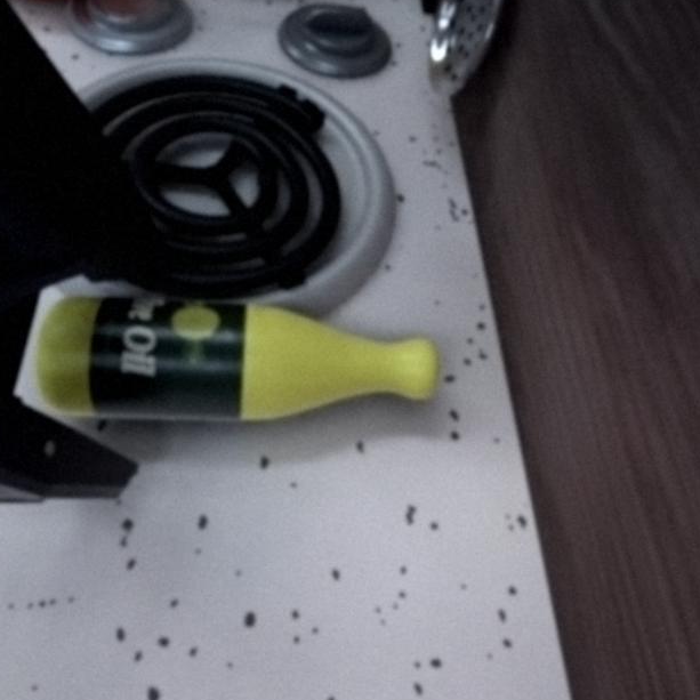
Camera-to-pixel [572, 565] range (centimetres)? Maybe 15.7 cm.
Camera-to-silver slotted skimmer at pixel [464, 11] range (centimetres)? Maybe 23.1 cm.
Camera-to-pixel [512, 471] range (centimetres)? Maybe 18.5 cm.
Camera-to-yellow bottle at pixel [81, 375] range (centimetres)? Maybe 14.5 cm.
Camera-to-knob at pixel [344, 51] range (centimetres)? Maybe 26.3 cm.
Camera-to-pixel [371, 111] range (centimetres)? Maybe 25.7 cm.
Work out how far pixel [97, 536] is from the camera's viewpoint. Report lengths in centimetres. Its depth is about 15.6 cm.
